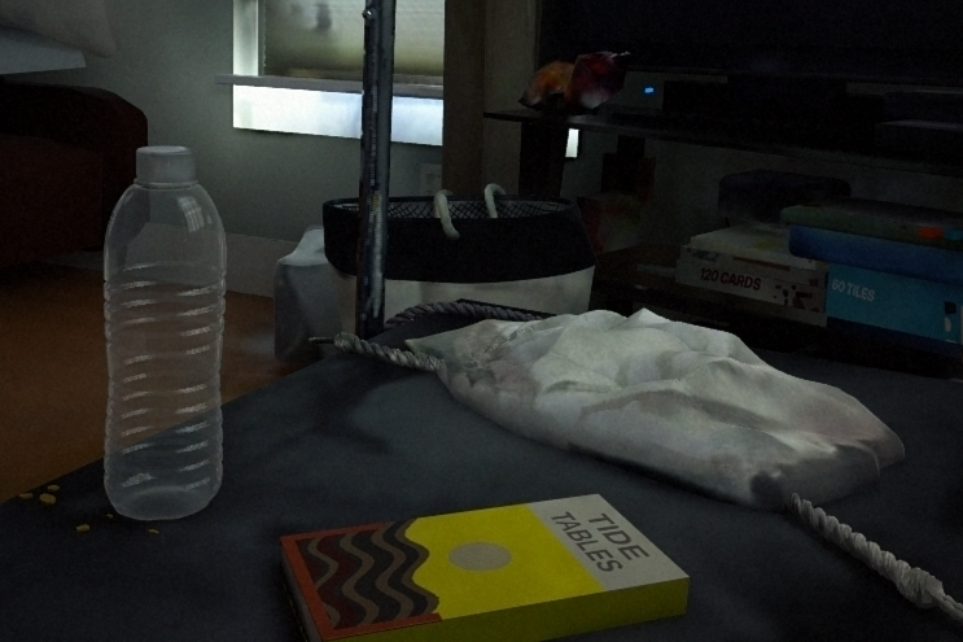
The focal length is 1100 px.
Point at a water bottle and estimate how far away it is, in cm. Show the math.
Position in the image: (169, 409)
Edge pixels: (165, 188), (165, 519)
Apparent size = 519 − 188 = 331 px
True size ≈ 17.4 cm
Depth = focal length × true size ÷ apparent size = 1100 × 17.4 ÷ 331 = 57.8 cm
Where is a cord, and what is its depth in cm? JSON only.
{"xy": [927, 593], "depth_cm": 52.0}
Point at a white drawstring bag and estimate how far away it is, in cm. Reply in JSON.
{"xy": [678, 426], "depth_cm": 66.3}
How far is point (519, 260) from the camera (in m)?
1.674
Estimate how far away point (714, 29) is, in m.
1.925
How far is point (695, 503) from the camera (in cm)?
62.8
